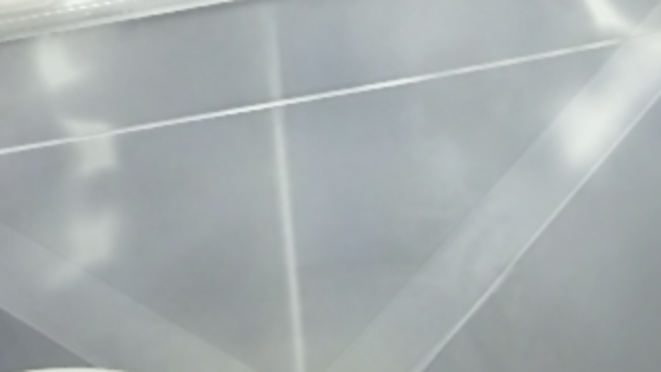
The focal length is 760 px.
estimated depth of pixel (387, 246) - 12.0 inches.
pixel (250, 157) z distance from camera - 12.8 inches.
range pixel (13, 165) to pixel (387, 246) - 6.4 inches.
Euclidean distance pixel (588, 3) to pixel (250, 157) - 6.4 inches.
